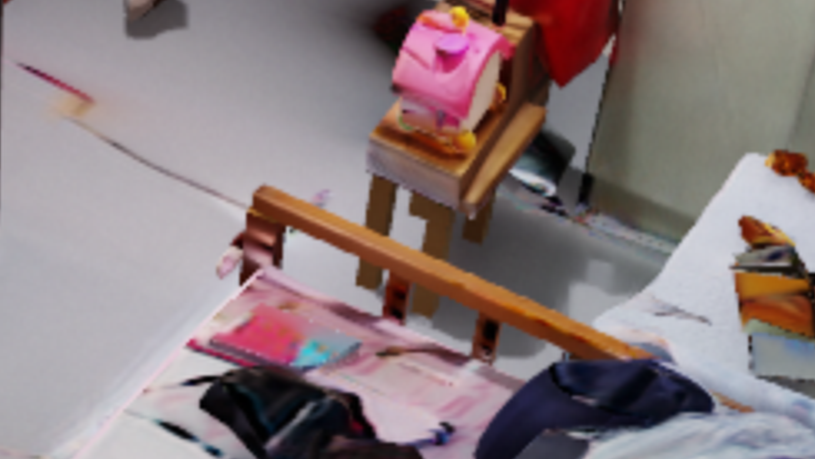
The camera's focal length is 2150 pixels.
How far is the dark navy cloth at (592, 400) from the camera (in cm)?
290.4
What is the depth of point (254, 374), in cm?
293.4
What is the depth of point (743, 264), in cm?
307.7
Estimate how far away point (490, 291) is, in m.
3.014
